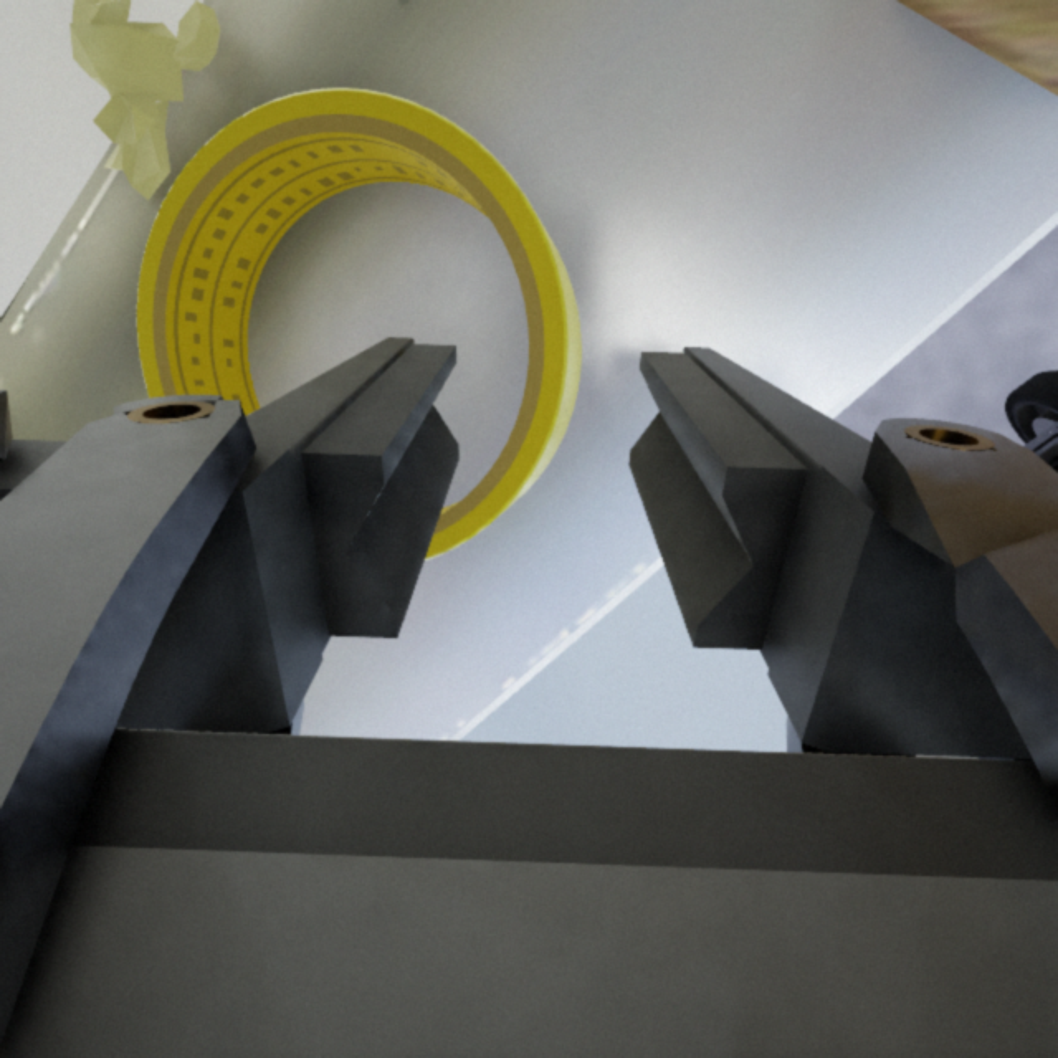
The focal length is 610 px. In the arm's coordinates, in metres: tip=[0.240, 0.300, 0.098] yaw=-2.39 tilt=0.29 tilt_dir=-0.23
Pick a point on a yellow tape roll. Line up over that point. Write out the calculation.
Yellow tape roll: at (232, 184)
Where the gripper would land: (557, 406)
Error right in the image ≈ -0.072 m
Error up in the image ≈ 0.043 m
Image right, in the arm's axes = (cos(yaw), sin(yaw)) = (cos(-2.39), sin(-2.39)) = (-0.731, -0.683)
Image up, in the arm's axes = (-sin(yaw), cos(yaw)) = (0.683, -0.731)
Move = error right × image right + error up × image up = -0.072 × (-0.731, -0.683) + 0.043 × (0.683, -0.731) = (0.082, 0.018) m
Goal = tip + move = (0.240, 0.300) + (0.082, 0.018) = (0.322, 0.318) m
Length of the move = √(0.082² + 0.018²) = 0.084 m
Lined up before the move (within 0.02 m)? 0.084 ≥ 0.02, so no
